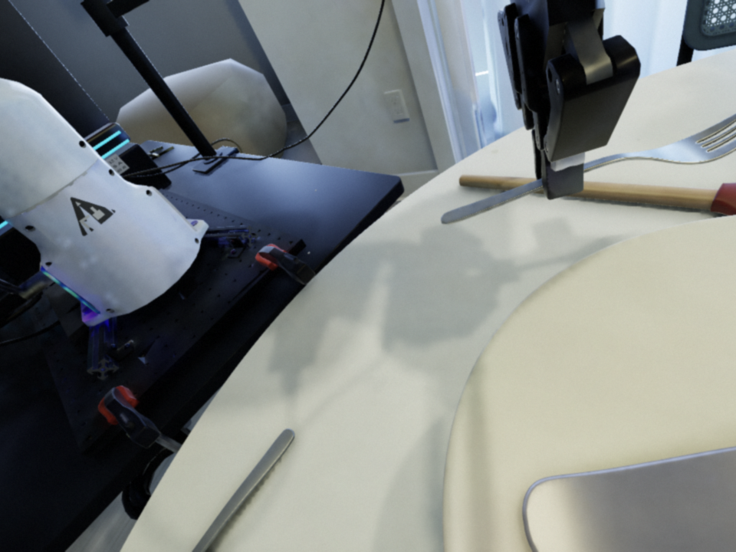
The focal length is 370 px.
Relative to the camera, the surface at (726, 78) sits at a depth of 0.369 m.
The depth gap between the silver fork located at (685, 153) and the farther silver spoon located at (274, 451) is 0.063 m.
For the surface at (530, 261) versus the surface at (62, 277), closer to the camera is the surface at (530, 261).
The camera's distance to the surface at (640, 196) comes out to 0.299 m.
The real-world distance between the silver spoon located at (274, 451) and the surface at (62, 277) is approximately 0.325 m.
